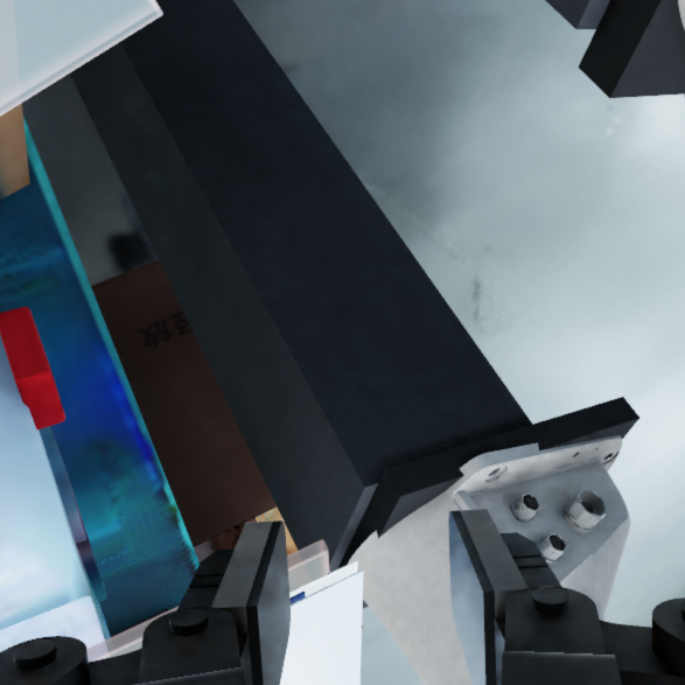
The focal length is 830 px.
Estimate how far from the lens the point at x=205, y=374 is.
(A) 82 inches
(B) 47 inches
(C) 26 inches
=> (B) 47 inches
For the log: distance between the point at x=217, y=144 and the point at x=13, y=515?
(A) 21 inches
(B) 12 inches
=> (A) 21 inches
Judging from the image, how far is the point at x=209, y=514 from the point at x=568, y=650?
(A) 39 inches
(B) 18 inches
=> (A) 39 inches
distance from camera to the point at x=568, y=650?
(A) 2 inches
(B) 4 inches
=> (B) 4 inches
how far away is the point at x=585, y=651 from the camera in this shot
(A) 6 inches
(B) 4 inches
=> (B) 4 inches
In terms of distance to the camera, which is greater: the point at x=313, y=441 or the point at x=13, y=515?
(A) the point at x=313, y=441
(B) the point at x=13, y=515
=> (A) the point at x=313, y=441
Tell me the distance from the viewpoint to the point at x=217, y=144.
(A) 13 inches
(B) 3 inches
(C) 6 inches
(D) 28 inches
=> (D) 28 inches
